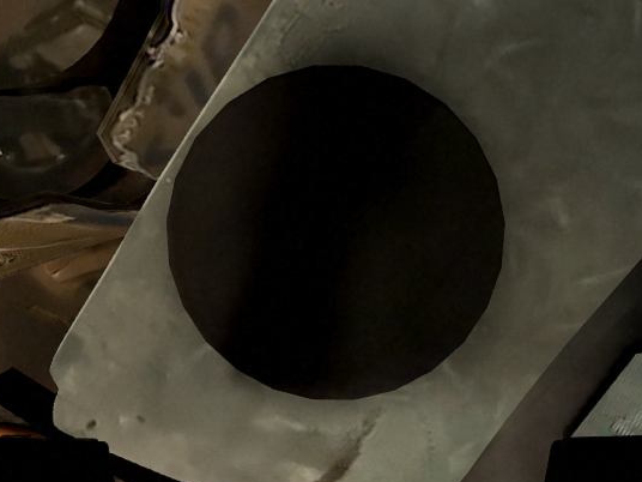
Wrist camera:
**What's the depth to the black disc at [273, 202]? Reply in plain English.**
I'd estimate 9.3 cm.

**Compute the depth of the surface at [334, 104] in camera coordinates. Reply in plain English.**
The camera is 9.1 cm from the surface at [334, 104].

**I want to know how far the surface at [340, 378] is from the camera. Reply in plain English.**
I'd say 10.0 cm.

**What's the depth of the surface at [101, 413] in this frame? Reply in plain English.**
Approximately 11.0 cm.

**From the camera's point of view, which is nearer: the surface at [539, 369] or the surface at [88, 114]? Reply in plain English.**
The surface at [539, 369] is in front.

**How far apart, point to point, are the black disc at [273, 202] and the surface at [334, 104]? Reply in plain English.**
About 2.9 cm, straight-line.

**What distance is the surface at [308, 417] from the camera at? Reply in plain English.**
Looks like 10.9 cm.

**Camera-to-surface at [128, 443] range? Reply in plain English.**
Somewhere near 11.2 cm.

